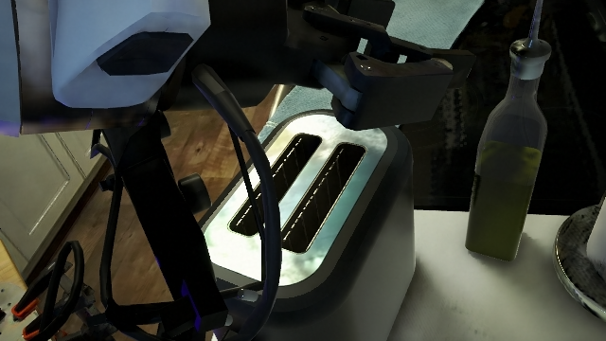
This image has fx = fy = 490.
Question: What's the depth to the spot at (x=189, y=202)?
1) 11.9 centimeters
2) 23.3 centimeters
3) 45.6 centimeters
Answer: 2

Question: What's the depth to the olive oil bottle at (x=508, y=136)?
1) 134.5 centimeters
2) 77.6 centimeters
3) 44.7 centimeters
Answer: 3

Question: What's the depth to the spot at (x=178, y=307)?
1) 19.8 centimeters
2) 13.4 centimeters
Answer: 1

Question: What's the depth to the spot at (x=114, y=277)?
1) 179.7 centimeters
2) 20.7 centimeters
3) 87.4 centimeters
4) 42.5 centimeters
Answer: 1

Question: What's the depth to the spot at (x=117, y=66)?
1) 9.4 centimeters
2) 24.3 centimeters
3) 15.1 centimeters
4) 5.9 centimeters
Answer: 3

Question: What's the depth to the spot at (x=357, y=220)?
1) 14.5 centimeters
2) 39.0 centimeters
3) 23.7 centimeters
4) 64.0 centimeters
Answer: 2

